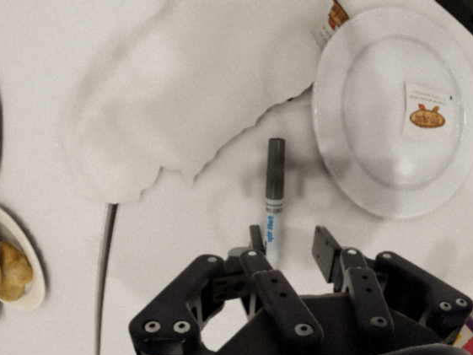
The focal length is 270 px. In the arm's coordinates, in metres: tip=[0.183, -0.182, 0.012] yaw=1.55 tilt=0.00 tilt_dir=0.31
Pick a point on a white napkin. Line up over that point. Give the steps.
White napkin: pixel (208, 72)
Going straight down, the gripper lands at: (278, 218)
Offset right in the image: about -0.056 m
Offset up in the image: about 0.110 m
Image right, in the arm's axes = (cos(yaw), sin(yaw)) = (cos(1.55), sin(1.55)) = (0.021, 1.000)
Image up, in the arm's axes = (-sin(yaw), cos(yaw)) = (-1.000, 0.021)
Move = offset right * image right + offset up * image up = -0.056 * (0.021, 1.000) + 0.110 * (-1.000, 0.021) = (-0.111, -0.054) m
New position = tip + move = (0.183, -0.182) + (-0.111, -0.054) = (0.072, -0.236) m
Length of the move = sqrt((-0.111)^2 + (-0.054)^2) = 0.123 m
Lined up before the move (within 0.02 m)? 0.123 >= 0.02, so no
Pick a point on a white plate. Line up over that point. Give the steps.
White plate: pixel (357, 152)
Going straight down, the gripper lands at: (278, 218)
Offset right in the image: about 0.065 m
Offset up in the image: about 0.054 m
Image right, in the arm's axes = (cos(yaw), sin(yaw)) = (cos(1.55), sin(1.55)) = (0.021, 1.000)
Image up, in the arm's axes = (-sin(yaw), cos(yaw)) = (-1.000, 0.021)
Move = offset right * image right + offset up * image up = 0.065 * (0.021, 1.000) + 0.054 * (-1.000, 0.021) = (-0.053, 0.066) m
New position = tip + move = (0.183, -0.182) + (-0.053, 0.066) = (0.130, -0.116) m
Length of the move = sqrt((-0.053)^2 + 0.066^2) = 0.085 m
Lined up before the move (within 0.02 m)? 0.085 >= 0.02, so no
